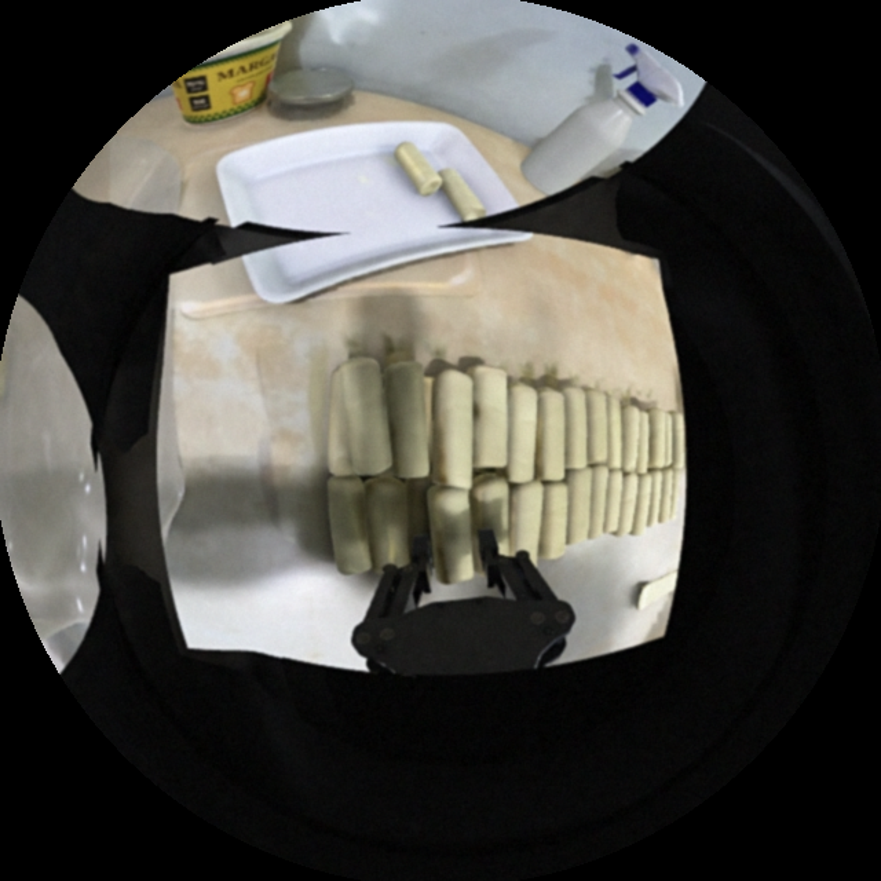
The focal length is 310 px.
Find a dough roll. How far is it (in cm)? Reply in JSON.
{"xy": [456, 558], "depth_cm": 17.9}
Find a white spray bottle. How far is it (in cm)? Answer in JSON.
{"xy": [573, 152], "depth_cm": 21.0}
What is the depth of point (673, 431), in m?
0.287
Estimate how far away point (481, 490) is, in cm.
18.7
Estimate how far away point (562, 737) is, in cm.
1.4
